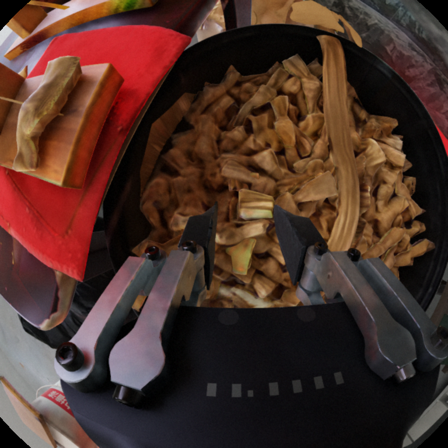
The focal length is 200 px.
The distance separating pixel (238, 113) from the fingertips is 10.0 cm.
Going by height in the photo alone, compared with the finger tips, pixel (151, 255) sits lower.
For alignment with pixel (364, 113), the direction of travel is right.
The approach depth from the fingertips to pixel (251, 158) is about 4.4 cm.
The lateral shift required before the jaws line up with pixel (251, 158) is 0.7 cm right.
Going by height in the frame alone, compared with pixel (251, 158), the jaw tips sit lower.
